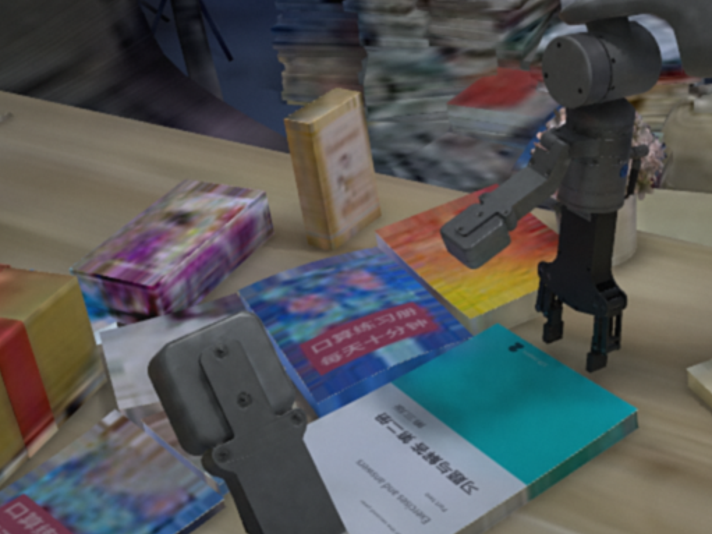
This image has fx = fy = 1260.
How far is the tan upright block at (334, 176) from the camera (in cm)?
138.8
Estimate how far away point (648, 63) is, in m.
1.01
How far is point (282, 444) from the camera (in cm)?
46.8
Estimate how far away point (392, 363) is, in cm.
113.3
